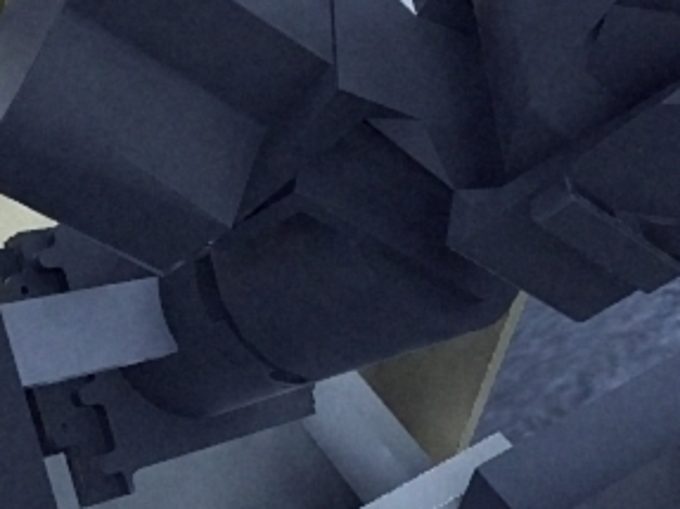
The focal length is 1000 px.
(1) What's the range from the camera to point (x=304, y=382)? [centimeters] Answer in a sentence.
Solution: The estimated depth of point (x=304, y=382) from the camera is 25.5 centimeters.
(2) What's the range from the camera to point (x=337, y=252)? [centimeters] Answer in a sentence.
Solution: The estimated depth of point (x=337, y=252) from the camera is 20.9 centimeters.
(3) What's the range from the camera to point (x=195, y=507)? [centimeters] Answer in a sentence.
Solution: The estimated depth of point (x=195, y=507) from the camera is 44.1 centimeters.
